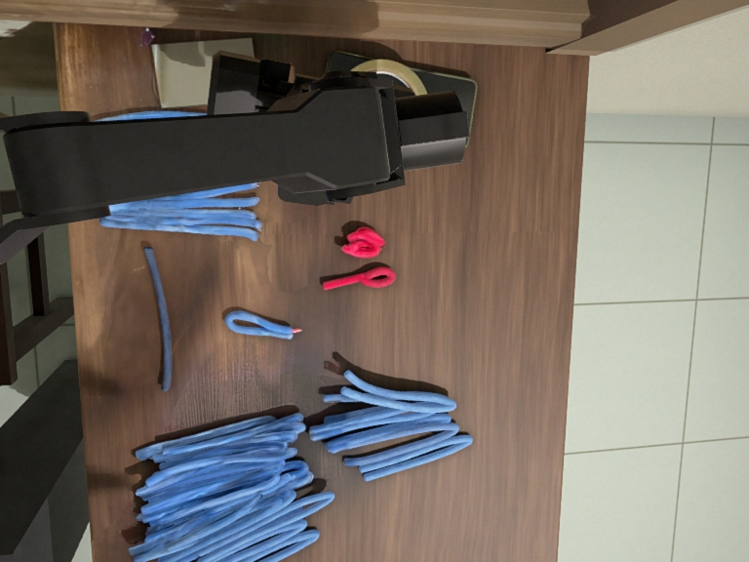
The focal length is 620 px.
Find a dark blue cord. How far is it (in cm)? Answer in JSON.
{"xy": [162, 305], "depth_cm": 64.5}
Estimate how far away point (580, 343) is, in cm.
161.6
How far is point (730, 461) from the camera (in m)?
1.780
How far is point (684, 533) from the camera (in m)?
1.789
